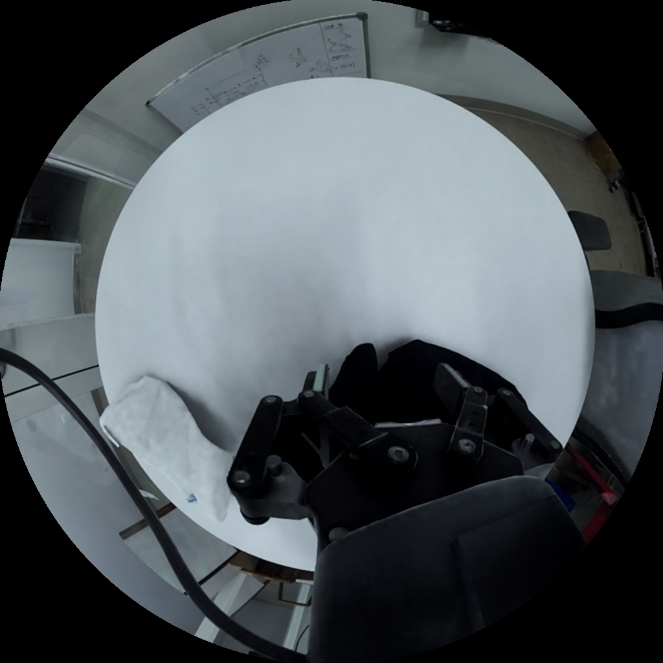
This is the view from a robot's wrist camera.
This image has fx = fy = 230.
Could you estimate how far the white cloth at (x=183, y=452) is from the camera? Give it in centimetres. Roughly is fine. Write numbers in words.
Twenty-one centimetres.
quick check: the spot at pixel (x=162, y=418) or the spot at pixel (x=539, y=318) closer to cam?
The spot at pixel (x=539, y=318).
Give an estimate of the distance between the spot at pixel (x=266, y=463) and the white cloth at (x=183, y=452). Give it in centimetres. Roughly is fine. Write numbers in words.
Twenty-three centimetres.
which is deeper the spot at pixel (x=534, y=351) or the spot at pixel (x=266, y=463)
The spot at pixel (x=534, y=351).
